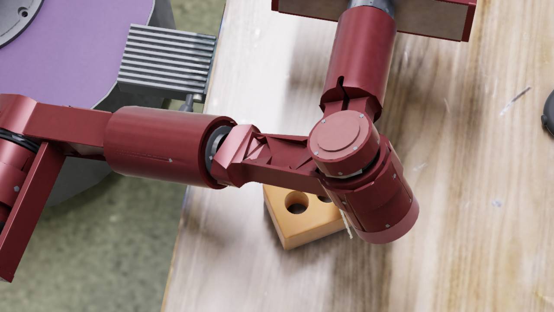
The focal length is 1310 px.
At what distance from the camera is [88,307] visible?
79.44 inches

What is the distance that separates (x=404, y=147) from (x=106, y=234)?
970mm

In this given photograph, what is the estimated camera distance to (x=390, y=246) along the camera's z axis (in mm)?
1142

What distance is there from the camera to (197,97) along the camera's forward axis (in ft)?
5.698

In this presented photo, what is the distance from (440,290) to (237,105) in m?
0.246

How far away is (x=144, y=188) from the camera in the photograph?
2.074 metres

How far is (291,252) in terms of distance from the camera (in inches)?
44.99

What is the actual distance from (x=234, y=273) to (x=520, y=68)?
0.318 metres

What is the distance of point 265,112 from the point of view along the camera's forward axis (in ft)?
3.884

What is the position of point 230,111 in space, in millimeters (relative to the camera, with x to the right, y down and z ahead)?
(-42, -40, 1185)

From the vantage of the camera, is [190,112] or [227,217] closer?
[190,112]

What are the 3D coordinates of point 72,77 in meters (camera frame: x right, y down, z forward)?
(-0.280, -0.107, 1.798)

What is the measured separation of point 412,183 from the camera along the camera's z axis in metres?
1.159

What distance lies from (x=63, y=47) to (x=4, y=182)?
27.52 inches

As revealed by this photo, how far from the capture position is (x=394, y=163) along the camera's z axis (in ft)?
3.170

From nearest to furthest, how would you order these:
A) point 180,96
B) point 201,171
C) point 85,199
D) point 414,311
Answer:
1. point 201,171
2. point 414,311
3. point 180,96
4. point 85,199

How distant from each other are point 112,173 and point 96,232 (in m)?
0.098

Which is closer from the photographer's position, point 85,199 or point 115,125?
point 115,125

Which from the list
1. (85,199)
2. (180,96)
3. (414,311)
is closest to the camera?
(414,311)

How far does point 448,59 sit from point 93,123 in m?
0.325

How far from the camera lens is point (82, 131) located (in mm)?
1127

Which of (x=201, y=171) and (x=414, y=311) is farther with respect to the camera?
(x=414, y=311)

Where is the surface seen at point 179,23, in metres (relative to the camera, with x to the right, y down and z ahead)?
(-0.160, -0.217, 2.161)
